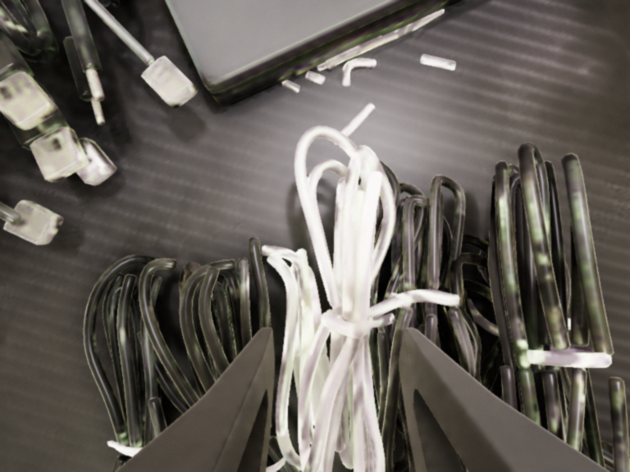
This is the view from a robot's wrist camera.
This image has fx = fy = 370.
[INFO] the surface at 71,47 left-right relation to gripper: Left
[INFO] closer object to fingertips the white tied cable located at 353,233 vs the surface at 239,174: The white tied cable located at 353,233
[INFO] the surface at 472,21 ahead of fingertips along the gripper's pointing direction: 89 mm
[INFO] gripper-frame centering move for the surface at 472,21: 54 mm right and 78 mm up
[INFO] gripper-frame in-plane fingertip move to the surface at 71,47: 86 mm left and 70 mm up
